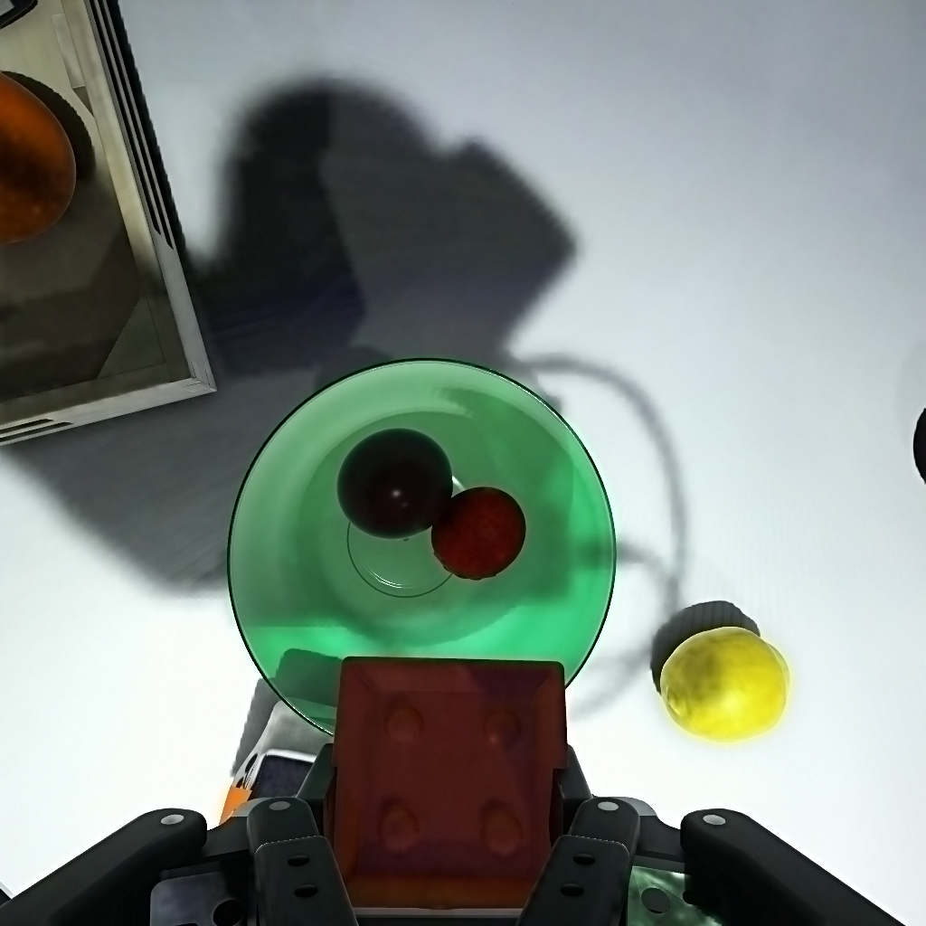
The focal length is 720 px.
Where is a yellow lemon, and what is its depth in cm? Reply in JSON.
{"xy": [739, 676], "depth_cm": 33.0}
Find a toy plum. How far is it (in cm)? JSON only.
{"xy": [391, 473], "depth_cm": 30.3}
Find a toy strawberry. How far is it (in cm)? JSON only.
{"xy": [494, 529], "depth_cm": 31.6}
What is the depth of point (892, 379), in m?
0.399
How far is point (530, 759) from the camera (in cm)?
16.8
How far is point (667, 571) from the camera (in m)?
0.380
